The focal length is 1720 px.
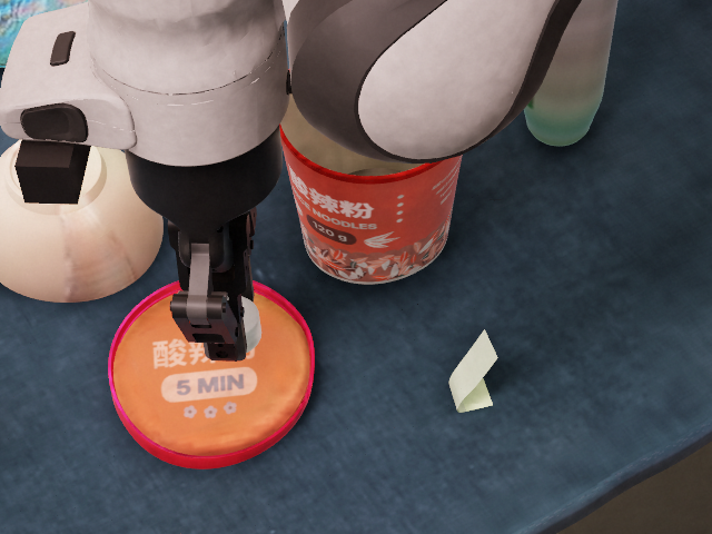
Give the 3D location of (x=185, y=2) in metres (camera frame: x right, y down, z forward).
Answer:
(-0.070, -0.108, 0.702)

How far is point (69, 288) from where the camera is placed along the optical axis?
1.006 meters

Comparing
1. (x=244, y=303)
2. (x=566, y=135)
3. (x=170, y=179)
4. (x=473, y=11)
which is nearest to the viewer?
(x=473, y=11)

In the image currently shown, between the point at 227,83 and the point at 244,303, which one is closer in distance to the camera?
the point at 227,83

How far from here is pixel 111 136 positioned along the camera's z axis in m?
0.773

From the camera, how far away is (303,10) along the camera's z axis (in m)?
0.659

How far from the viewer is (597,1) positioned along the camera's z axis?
0.970m

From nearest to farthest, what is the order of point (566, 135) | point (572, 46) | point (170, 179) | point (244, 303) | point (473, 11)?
point (473, 11), point (170, 179), point (244, 303), point (572, 46), point (566, 135)

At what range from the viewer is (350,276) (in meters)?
1.011

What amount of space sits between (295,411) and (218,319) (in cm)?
14.2

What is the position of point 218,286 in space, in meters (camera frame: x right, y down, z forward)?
(-0.069, 0.010, 0.870)

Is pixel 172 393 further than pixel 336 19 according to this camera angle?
Yes

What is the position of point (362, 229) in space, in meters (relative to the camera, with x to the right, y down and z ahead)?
(0.003, -0.021, 0.964)

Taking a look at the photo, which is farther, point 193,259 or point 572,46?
point 572,46

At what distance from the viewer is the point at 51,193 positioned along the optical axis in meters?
0.794

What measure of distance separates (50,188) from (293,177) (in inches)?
8.02

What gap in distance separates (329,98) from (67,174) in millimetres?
177

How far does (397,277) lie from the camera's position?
1016mm

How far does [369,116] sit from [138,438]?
1.166ft

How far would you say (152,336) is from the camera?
3.234 ft

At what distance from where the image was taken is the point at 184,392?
96.2 centimetres

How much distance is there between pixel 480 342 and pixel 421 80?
1.042 feet

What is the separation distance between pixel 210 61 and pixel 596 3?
0.316 metres
